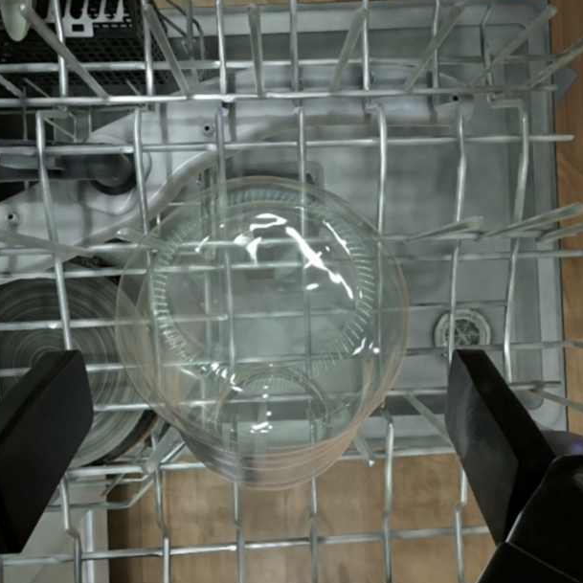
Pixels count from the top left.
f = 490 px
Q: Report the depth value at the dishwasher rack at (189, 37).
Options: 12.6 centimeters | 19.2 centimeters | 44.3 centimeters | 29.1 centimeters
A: 44.3 centimeters
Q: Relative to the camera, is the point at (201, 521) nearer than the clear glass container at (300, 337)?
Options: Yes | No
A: No
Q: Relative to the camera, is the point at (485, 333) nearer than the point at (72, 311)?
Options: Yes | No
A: No
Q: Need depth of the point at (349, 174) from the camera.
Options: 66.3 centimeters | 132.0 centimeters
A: 66.3 centimeters
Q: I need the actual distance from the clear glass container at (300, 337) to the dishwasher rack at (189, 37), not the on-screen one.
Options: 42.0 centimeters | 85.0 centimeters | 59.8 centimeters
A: 42.0 centimeters
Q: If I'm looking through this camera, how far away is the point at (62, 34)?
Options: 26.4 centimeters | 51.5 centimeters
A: 26.4 centimeters
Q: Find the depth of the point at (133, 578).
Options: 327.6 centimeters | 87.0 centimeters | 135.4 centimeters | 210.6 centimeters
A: 87.0 centimeters
